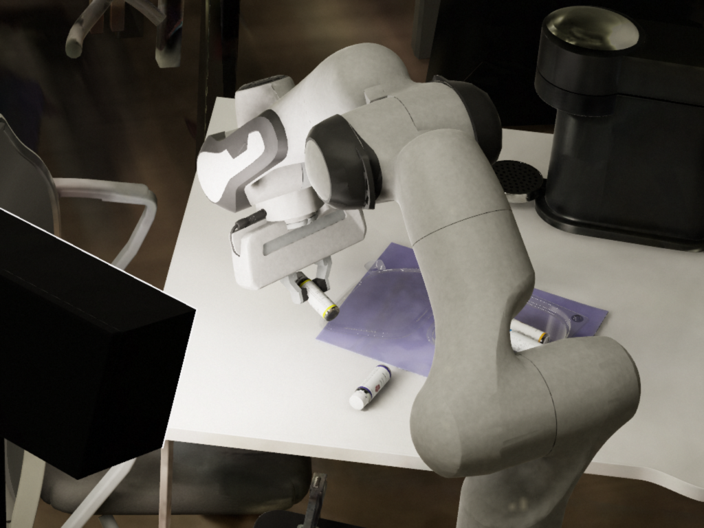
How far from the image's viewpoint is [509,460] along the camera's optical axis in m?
2.29

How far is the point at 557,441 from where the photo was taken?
2.31 meters

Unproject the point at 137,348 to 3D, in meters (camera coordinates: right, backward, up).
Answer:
(-0.228, -2.430, -0.089)

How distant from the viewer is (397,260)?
3205 millimetres

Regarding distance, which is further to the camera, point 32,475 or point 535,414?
point 32,475

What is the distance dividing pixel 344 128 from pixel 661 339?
848 millimetres

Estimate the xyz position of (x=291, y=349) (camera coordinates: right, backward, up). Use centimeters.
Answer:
(-8.0, -302.6, -11.3)

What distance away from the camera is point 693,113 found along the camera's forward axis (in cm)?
316.1

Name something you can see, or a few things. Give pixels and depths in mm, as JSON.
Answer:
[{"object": "white bottle", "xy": [313, 293], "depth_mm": 2974}]

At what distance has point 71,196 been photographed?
340.8 centimetres

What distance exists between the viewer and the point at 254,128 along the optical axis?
8.720 ft

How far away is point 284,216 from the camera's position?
291.1 centimetres

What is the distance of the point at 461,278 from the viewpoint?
7.588ft

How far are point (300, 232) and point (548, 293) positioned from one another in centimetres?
41.2

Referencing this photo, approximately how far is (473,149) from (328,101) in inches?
9.00

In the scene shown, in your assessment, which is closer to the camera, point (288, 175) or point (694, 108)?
point (288, 175)

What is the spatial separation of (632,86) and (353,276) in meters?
0.47

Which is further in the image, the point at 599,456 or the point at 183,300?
the point at 183,300
